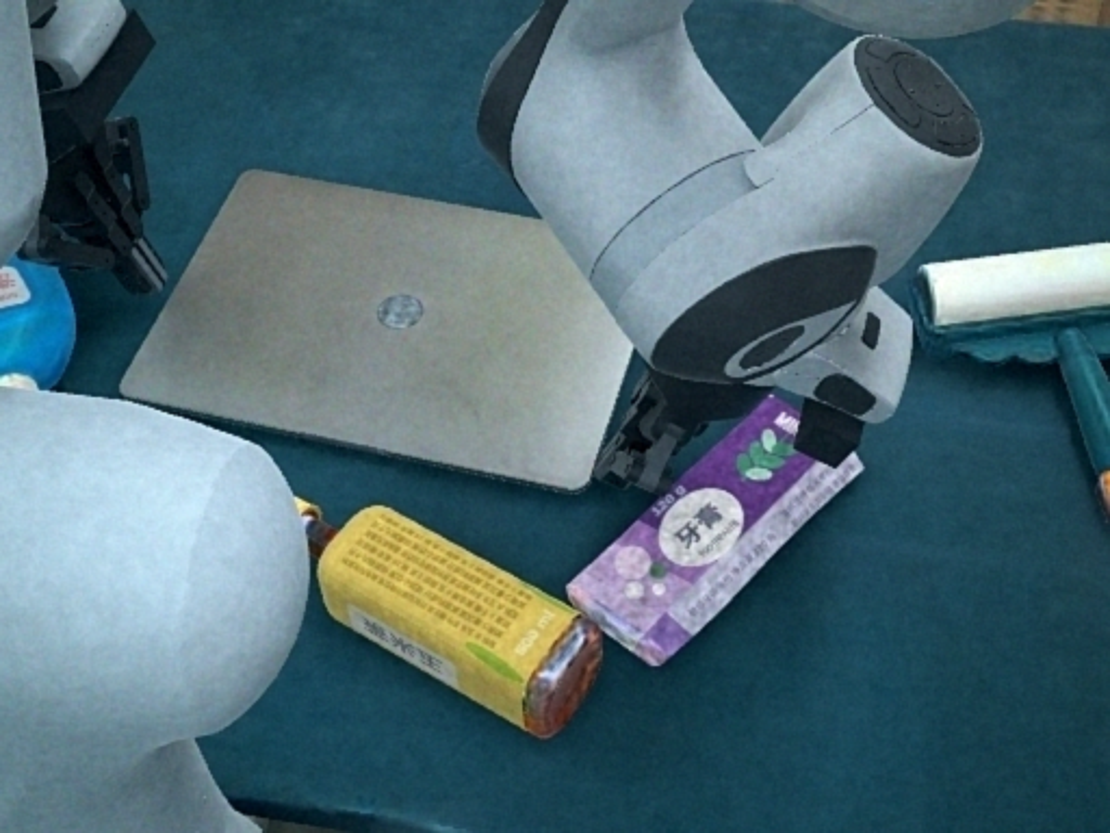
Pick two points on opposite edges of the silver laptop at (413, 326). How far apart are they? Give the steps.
True size: about 30.3 cm
Opposite edges: (180, 278), (626, 371)
Size in pixels = sqrt((626 - 180)^2 + (371 - 278)^2) = 456 px
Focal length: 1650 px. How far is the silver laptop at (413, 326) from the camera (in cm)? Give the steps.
Distance = focal length * true size / size in pixels = 1650 * 30.3 / 456 = 109.6 cm
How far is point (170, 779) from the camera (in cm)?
63.8
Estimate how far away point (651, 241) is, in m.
0.677
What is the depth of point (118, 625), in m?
0.480
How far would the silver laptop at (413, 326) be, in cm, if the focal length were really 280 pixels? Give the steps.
Distance = focal length * true size / size in pixels = 280 * 30.3 / 456 = 18.6 cm
